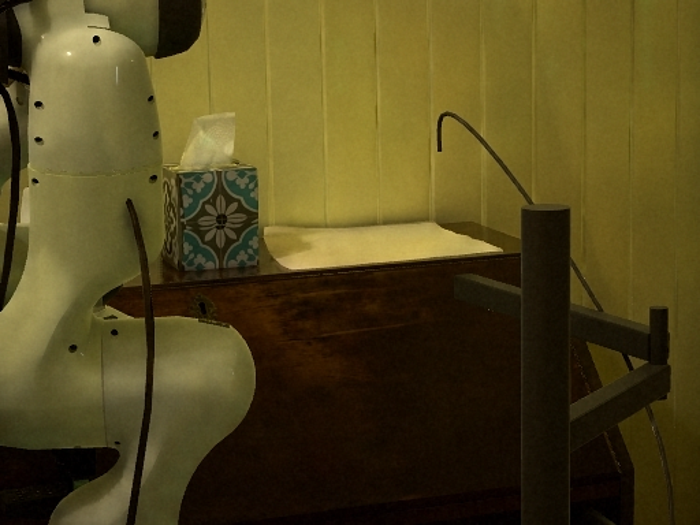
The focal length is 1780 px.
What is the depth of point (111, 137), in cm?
142.3
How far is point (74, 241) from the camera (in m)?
1.441
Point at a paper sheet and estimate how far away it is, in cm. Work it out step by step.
Position in the image: (384, 245)
Edges: (268, 248), (483, 240)
Span in pixels = √((483 - 268)² + (248 - 240)²) = 215 px
Real span ≈ 30.2 cm
Distance = focal length · real span / span in pixels = 1780 · 30.2 / 215 = 250.0 cm
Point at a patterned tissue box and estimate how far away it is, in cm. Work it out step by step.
Position in the image: (227, 200)
Edges: (209, 114), (209, 269)
Span in pixels = 269 - 114 = 155 px
Real span ≈ 21.1 cm
Distance = focal length · real span / span in pixels = 1780 · 21.1 / 155 = 242.3 cm
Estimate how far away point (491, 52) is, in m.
2.671
